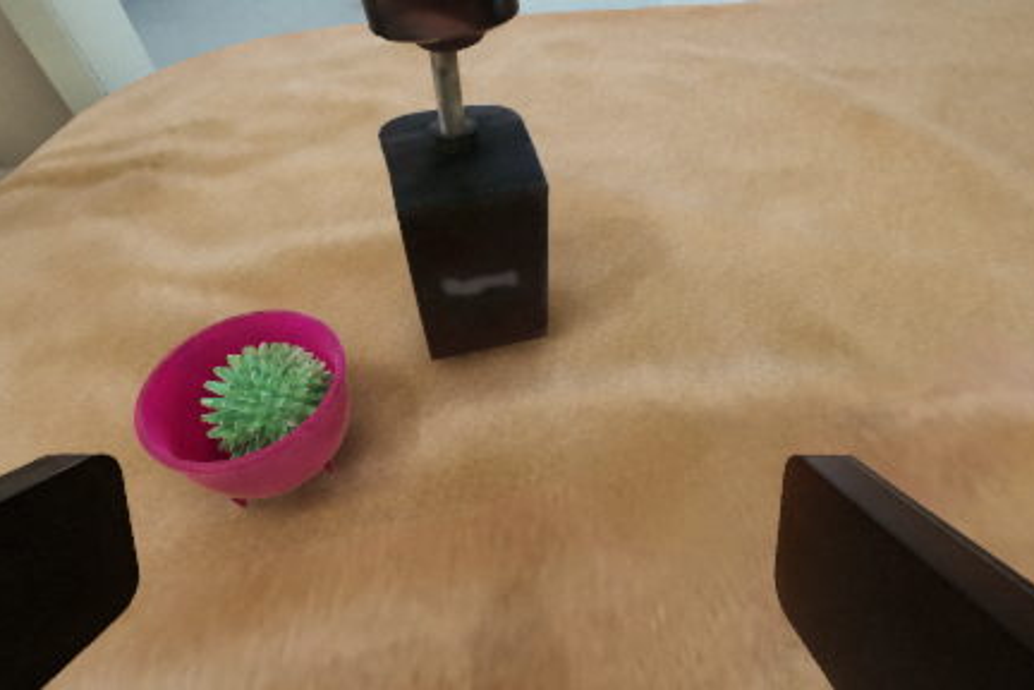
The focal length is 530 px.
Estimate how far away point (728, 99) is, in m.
0.353
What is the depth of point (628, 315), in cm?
22.1
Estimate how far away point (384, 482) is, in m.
0.174
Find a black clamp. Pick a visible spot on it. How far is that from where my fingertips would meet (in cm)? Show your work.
Where the fingertips would meet: pixel (465, 474), depth ~ 8.2 cm
Black clamp: pixel (455, 240), depth ~ 16.4 cm
Ahead = object depth - fingertip depth = 16.4 - 8.2 = 8.2 cm
Right of the fingertips ~ -1.3 cm
Down from the fingertips ~ -5.2 cm
Total distance = sqrt(ahead**2 + right**2 + down**2) = sqrt(8.2**2 + (-1.3)**2 + (-5.2)**2) = 9.8 cm
